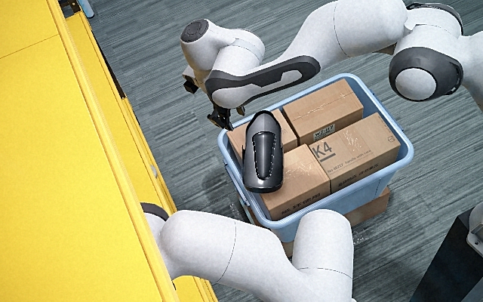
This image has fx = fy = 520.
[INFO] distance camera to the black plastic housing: 186 cm.
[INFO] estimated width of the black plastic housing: 14 cm.
